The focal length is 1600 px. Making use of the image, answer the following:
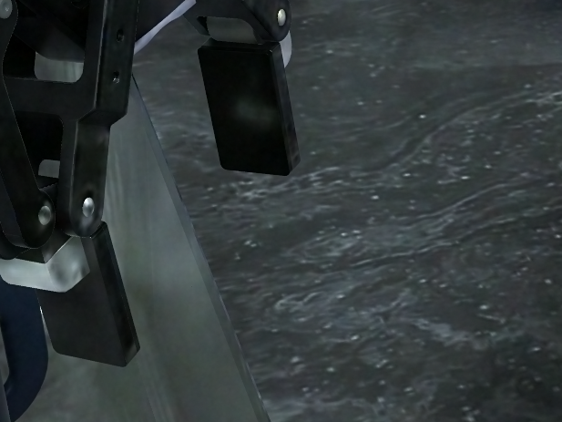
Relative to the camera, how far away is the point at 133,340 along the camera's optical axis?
1.218ft

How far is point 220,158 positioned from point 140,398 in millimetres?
233

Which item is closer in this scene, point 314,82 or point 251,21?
point 251,21

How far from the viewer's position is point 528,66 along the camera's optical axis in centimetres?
58.3

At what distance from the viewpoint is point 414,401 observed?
1.492 ft

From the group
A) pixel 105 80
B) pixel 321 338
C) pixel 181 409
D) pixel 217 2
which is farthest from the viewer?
pixel 181 409

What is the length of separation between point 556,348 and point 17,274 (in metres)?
0.185

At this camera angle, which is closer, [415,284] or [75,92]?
[75,92]

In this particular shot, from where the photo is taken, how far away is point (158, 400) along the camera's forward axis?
63.7cm

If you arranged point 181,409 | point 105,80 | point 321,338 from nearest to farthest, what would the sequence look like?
point 105,80 < point 321,338 < point 181,409

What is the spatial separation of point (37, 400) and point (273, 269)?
195 millimetres

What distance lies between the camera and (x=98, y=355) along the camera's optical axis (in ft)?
1.224

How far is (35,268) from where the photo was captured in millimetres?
347

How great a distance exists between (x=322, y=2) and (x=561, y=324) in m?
0.194

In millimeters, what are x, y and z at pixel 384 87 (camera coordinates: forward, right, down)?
(575, 37, -44)

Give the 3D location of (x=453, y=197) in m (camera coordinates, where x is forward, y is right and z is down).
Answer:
(0.525, 0.057, -0.004)

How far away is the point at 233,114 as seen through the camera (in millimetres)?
424

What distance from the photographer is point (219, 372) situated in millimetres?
529

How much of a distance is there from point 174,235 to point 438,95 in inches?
4.20

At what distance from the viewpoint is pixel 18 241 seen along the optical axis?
32.7 centimetres

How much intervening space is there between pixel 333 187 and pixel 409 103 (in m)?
0.055

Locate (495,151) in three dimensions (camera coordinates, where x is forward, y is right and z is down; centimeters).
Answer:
(54.4, 7.3, -2.0)
